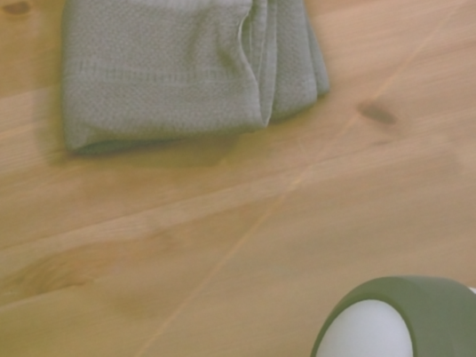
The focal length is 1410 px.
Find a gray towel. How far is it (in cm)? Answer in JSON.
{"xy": [139, 86], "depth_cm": 119.1}
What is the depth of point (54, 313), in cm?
115.1
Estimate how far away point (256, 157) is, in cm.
121.1
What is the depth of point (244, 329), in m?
1.140
